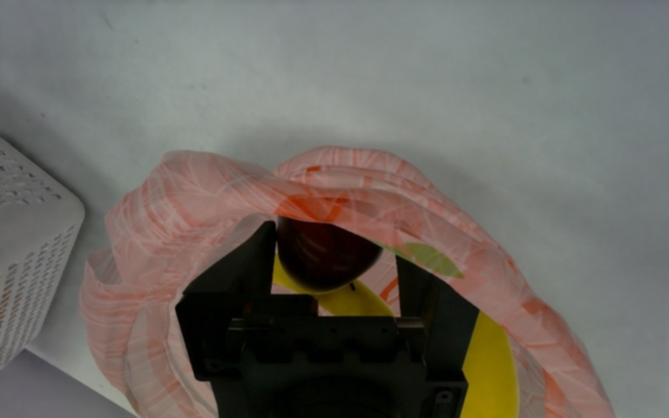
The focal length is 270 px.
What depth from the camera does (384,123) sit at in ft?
0.656

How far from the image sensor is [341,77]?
19.5 centimetres

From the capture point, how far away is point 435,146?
19.9 centimetres

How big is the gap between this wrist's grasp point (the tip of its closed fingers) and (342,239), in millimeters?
40

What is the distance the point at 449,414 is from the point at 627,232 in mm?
181

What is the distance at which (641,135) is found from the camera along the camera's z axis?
0.564 feet

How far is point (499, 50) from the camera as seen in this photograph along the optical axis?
0.171 metres

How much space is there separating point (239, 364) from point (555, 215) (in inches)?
8.96

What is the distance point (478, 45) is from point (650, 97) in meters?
0.107

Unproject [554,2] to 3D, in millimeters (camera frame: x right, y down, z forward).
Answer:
(129, -121, 158)

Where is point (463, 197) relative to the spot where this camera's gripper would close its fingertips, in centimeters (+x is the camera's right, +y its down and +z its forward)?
(9.9, -3.0, 0.9)

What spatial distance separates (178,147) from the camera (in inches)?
9.52

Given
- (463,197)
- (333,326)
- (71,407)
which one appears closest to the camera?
(333,326)

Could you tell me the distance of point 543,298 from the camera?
22.3cm

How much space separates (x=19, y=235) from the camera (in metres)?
0.220

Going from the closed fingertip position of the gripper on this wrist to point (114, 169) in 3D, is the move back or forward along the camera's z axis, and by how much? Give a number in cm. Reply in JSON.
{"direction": "forward", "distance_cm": 6.6}

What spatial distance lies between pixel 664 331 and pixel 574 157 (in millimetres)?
166

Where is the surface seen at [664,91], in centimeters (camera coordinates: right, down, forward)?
(19.8, -7.1, 16.2)

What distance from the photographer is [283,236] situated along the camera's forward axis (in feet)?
0.552

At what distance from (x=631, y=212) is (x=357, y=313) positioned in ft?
0.678

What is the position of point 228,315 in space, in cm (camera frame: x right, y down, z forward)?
(-4.7, 4.7, 12.0)

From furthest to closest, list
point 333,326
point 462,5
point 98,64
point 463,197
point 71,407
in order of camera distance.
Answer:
1. point 71,407
2. point 98,64
3. point 463,197
4. point 462,5
5. point 333,326

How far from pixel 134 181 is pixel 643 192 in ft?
1.355

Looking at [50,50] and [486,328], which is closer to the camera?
[486,328]

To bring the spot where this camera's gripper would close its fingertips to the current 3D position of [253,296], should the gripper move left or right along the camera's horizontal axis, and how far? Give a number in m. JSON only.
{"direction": "left", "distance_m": 0.035}

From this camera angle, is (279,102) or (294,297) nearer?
(294,297)
